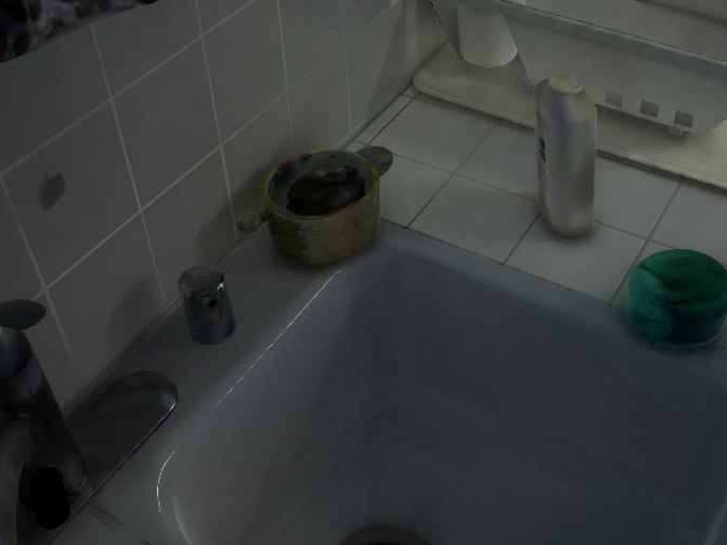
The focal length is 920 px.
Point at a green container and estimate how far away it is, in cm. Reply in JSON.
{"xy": [668, 297], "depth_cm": 81.3}
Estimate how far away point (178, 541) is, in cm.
72.9
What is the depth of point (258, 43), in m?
0.84
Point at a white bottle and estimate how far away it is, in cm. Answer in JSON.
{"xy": [570, 206], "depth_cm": 91.5}
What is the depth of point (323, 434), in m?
0.99
